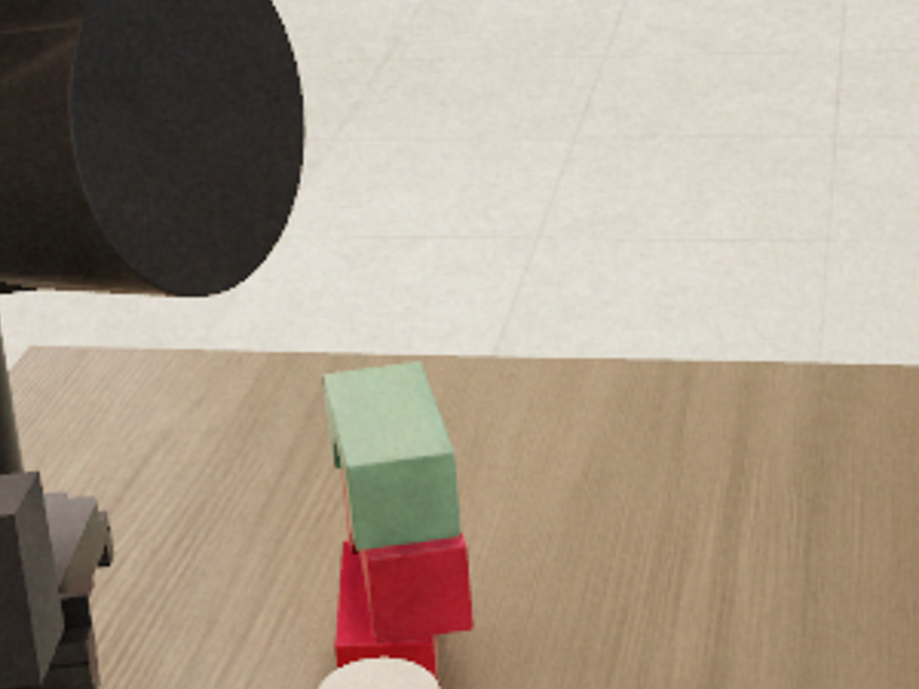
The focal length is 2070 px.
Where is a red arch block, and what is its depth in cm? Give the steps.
Location: (439, 604)
Edges: (362, 564), (467, 548)
Span in the image = sqrt((467 - 362)^2 + (564 - 548)^2) = 106 px
Real span ≈ 3.1 cm
Distance = focal length * real span / span in the image = 2070 * 3.1 / 106 = 60.5 cm
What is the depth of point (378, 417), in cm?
62.0
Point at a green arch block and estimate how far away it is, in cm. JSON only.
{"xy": [378, 408], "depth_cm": 62.6}
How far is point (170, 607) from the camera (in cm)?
70.2
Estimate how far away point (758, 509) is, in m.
0.71
